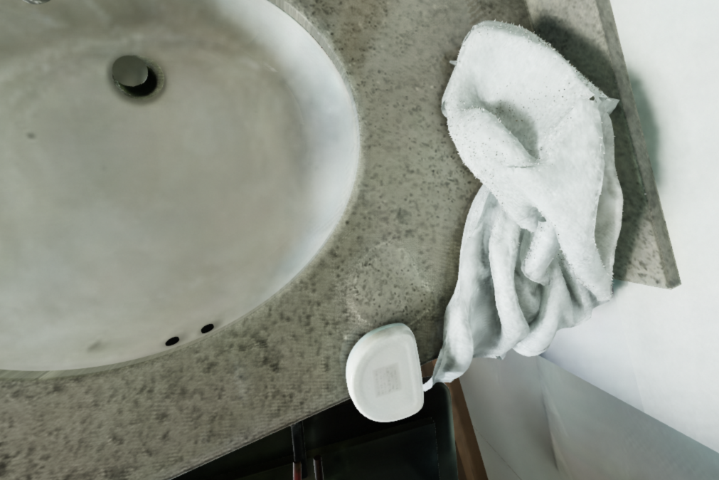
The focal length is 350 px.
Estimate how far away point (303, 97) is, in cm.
42.0
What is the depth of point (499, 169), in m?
0.289
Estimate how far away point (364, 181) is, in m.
0.338
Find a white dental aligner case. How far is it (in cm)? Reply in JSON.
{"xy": [389, 368], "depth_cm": 30.9}
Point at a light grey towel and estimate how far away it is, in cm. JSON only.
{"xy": [536, 283], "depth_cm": 38.2}
